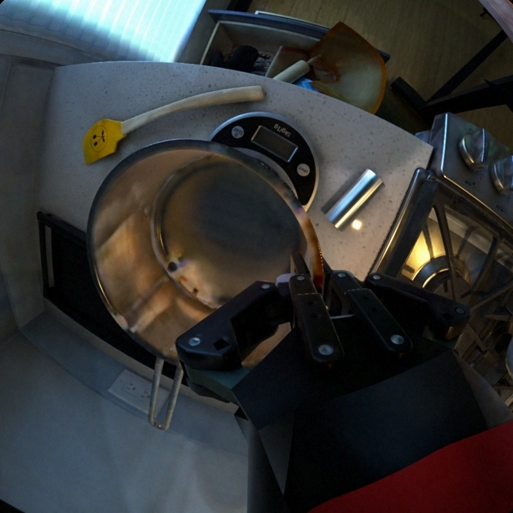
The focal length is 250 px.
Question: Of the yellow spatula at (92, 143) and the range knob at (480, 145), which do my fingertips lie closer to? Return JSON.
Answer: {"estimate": "range knob"}

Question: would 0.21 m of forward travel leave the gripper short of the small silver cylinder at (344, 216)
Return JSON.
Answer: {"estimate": false}

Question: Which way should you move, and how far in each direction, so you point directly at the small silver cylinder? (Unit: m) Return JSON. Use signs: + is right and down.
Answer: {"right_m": 0.071, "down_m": -0.011}

